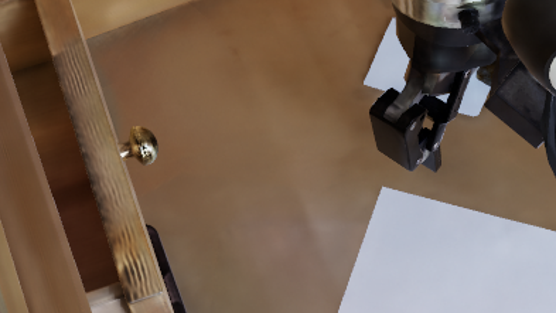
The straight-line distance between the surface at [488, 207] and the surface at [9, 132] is 17.3 inches.
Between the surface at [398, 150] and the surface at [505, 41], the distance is 4.8 inches.
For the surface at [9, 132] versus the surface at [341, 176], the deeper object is the surface at [341, 176].
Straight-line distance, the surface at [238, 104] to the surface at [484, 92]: 6.8 inches.
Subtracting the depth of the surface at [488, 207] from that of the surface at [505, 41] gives -7.3 inches.
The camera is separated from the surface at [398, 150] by 30.5 inches.
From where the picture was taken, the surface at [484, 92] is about 35.5 inches away.
